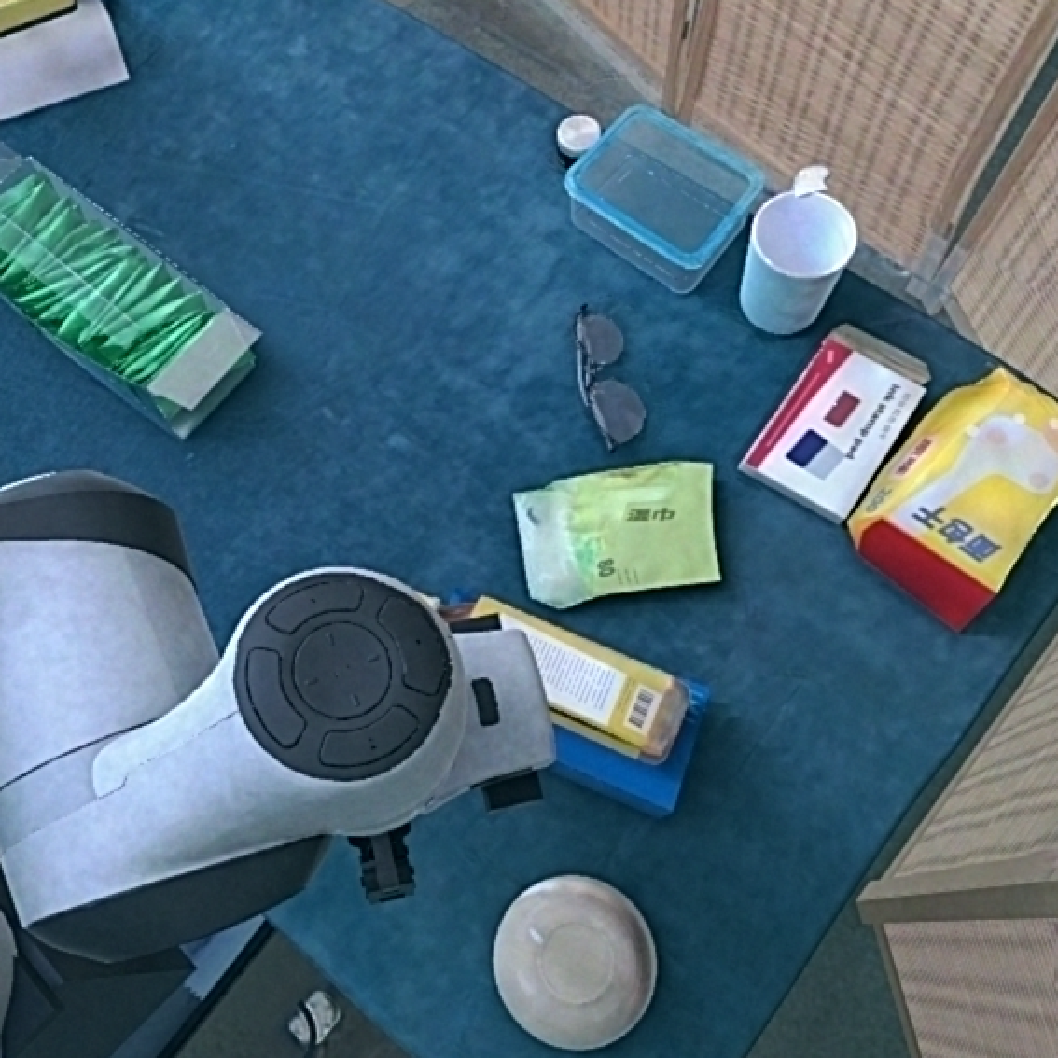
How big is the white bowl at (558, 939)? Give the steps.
Physical size ≈ 10.9 cm
Edges: (494, 962), (656, 962)
Size in pixels = 656 − 494 = 162 px
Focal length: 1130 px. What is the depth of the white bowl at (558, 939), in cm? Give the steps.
Distance from the camera = focal length × physical size ÷ size in pixels = 1130 × 10.9 ÷ 162 = 76.0 cm
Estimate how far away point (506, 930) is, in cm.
77.9
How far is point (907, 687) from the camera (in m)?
0.848
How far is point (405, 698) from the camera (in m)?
0.363
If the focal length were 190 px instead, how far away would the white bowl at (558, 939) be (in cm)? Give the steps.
Distance from the camera = focal length × physical size ÷ size in pixels = 190 × 10.9 ÷ 162 = 12.8 cm
